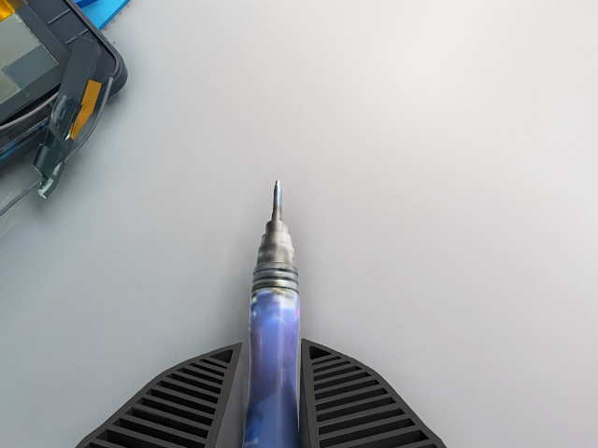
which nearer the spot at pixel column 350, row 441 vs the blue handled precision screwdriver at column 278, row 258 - The spot at pixel column 350, row 441
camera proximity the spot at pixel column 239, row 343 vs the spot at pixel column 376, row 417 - The spot at pixel column 376, row 417
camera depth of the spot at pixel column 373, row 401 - 14.6 cm
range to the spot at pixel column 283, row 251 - 18.2 cm
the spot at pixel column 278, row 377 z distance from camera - 17.1 cm
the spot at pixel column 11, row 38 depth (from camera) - 21.4 cm
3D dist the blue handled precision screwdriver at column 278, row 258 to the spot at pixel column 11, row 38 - 9.6 cm
